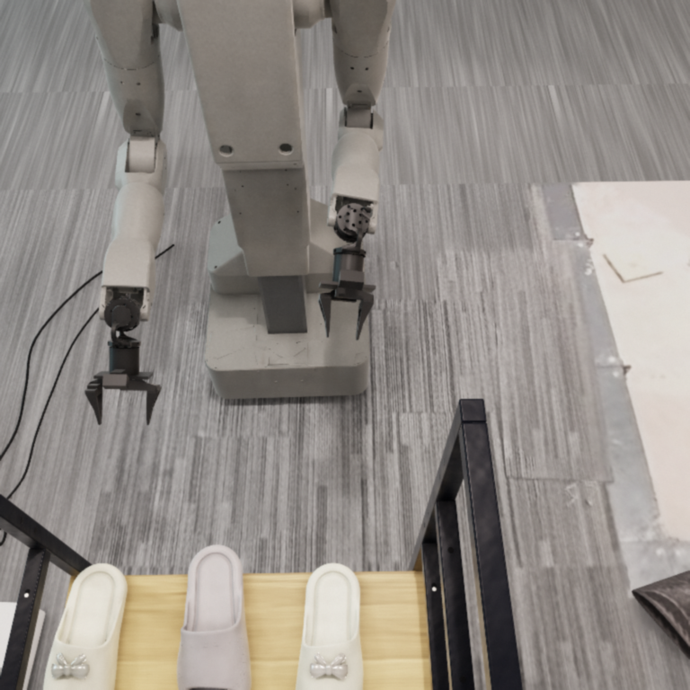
Let me check the distance from the shoe rack at (417,633) to the spot at pixel (411,508).
(A) 0.50 m
(B) 0.99 m
(C) 1.40 m
(D) 0.70 m
B
need distance the grey slipper at (213,574) to the cream slipper at (83,627)
(A) 0.41 m
(B) 0.21 m
B
Of the spot at pixel (215,459) and the cream slipper at (83,627), is the latter farther from the camera?
(A) Yes
(B) No
B
What's the depth of the shoe rack at (417,633) in this frame?
(A) 1.07 m
(B) 7.82 m
(C) 2.08 m
(D) 4.03 m
A
Tell me the distance from the viewpoint to the grey slipper at (213,574).
(A) 2.41 m
(B) 1.10 m
B
The spot at pixel (191,507) from the spot at pixel (215,459), distance?
(A) 0.26 m
(B) 0.16 m
B
